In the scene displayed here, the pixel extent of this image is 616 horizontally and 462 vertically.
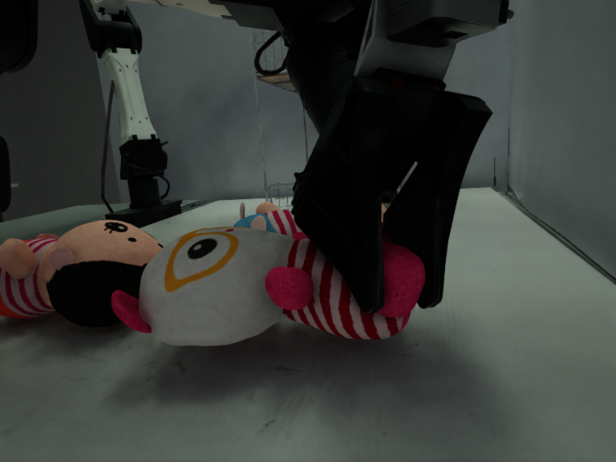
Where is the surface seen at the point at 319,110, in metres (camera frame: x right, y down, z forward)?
(0.008, -0.080, 0.294)

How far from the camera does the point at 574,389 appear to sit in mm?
245

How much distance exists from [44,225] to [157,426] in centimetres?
93.8

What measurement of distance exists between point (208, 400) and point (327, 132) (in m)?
0.175

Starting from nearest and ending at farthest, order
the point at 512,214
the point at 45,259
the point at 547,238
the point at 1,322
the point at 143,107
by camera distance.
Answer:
the point at 45,259 → the point at 1,322 → the point at 547,238 → the point at 512,214 → the point at 143,107

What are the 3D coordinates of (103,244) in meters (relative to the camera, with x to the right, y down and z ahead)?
(-0.167, 0.011, 0.362)

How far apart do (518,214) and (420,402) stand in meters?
0.570

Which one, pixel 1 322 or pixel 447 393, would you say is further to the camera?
pixel 1 322

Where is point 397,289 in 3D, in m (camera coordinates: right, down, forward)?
(0.051, 0.033, 0.251)

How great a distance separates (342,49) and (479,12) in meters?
0.119

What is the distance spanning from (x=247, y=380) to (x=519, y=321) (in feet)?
0.678

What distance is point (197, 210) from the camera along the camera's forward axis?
1.075m

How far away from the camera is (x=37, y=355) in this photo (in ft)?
1.125

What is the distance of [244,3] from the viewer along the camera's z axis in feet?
0.992

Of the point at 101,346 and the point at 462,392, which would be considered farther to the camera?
the point at 101,346

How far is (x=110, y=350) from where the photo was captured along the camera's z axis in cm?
34.1

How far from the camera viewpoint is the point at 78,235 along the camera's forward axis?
0.371 m

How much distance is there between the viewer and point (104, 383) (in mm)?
292

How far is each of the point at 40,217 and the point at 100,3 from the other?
57.4cm

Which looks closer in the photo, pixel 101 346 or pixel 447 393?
pixel 447 393

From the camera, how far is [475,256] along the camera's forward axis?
50.7 cm

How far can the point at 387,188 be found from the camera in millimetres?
322

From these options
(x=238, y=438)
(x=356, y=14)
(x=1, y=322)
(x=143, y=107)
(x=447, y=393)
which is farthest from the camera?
(x=143, y=107)
